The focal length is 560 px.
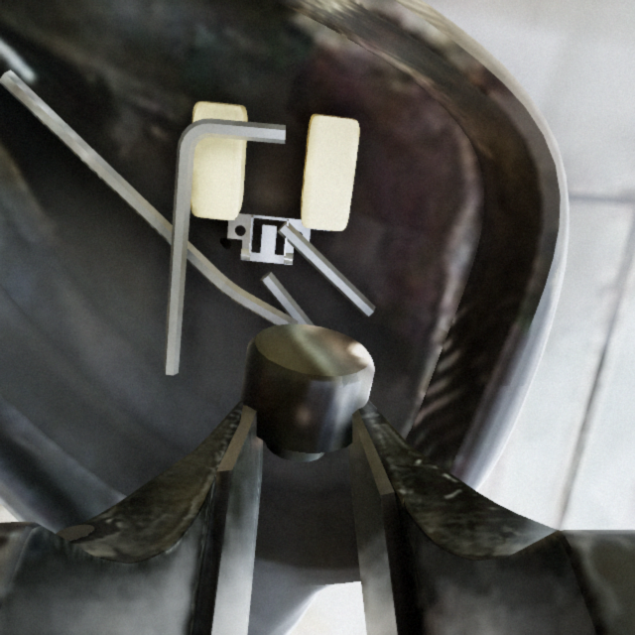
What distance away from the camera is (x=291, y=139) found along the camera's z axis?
0.16 meters

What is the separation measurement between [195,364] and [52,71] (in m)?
0.09

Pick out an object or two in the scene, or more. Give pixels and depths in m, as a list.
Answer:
- black cap [297,403]: 0.123 m
- pale yellow twin blocks [326,187]: 0.152 m

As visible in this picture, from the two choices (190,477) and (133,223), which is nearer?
(190,477)

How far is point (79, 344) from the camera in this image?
0.569ft

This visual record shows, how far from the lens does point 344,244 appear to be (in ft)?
0.56

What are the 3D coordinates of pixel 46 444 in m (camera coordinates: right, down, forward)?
(-0.072, 0.034, 0.150)

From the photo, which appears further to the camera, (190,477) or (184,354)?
(184,354)

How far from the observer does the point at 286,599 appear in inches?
6.79

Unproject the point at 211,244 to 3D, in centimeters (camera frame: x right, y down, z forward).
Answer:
(-3.2, -2.2, 17.1)

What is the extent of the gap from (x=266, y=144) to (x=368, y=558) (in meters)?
0.11

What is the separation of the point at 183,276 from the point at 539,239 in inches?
3.60

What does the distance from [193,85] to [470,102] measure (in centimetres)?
7.4

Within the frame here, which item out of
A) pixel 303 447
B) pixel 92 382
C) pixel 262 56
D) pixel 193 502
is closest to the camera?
pixel 193 502

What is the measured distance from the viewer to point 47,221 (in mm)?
166

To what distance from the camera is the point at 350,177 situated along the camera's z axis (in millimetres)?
152

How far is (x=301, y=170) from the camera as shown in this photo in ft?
0.54

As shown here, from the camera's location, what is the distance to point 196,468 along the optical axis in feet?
0.31
